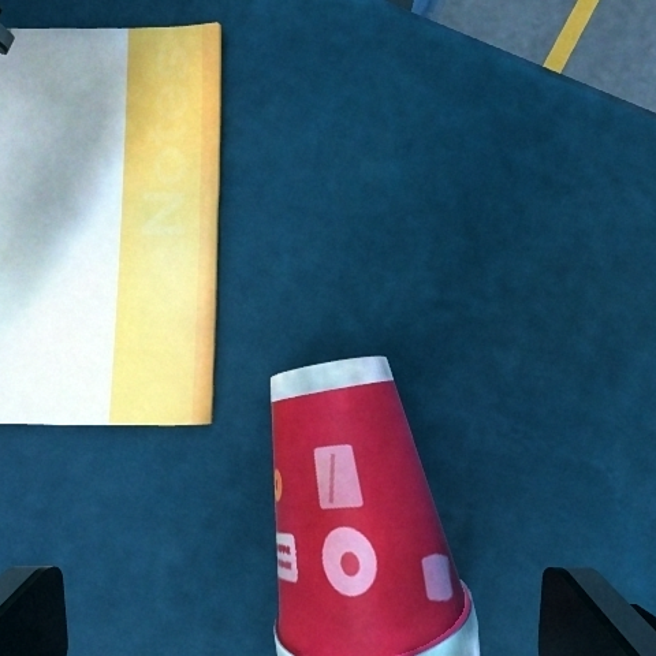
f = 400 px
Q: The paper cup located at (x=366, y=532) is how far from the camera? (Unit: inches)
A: 5.3
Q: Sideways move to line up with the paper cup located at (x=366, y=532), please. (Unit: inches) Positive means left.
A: -0.7
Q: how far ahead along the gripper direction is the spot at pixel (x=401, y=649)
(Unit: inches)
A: 1.6
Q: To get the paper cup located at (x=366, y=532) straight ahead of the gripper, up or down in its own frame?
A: down
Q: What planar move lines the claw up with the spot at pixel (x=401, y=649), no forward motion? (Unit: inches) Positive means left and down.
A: [-1.1, +2.2]
